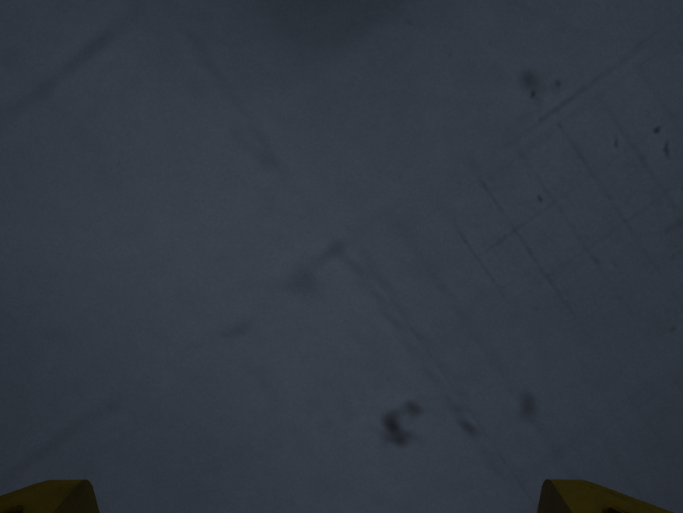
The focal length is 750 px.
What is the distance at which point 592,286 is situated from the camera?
12.41 inches

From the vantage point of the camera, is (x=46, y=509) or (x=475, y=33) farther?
(x=475, y=33)

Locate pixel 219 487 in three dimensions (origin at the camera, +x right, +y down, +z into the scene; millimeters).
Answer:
(-53, 101, 329)

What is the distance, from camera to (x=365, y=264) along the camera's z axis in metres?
0.320

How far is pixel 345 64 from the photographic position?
0.317m

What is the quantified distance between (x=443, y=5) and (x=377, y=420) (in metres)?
0.177

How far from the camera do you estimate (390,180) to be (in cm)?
31.8

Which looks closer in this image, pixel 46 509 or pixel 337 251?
pixel 46 509

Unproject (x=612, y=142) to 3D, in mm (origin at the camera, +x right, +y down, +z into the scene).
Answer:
(113, -47, 312)

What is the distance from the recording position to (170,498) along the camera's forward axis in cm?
33.0

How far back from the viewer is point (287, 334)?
0.324 m

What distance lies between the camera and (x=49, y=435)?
1.089ft

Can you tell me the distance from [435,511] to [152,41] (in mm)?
234

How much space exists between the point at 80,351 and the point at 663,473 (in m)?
0.256

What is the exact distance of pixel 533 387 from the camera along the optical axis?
0.319 metres

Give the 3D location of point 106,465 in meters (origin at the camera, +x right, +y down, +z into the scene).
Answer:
(-0.103, 0.092, 0.331)

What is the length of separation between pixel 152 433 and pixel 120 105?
0.142 meters

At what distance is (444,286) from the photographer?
1.046 ft

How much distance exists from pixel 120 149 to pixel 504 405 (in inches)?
7.77

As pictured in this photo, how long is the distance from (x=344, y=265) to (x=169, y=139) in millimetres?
92

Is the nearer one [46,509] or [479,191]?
[46,509]
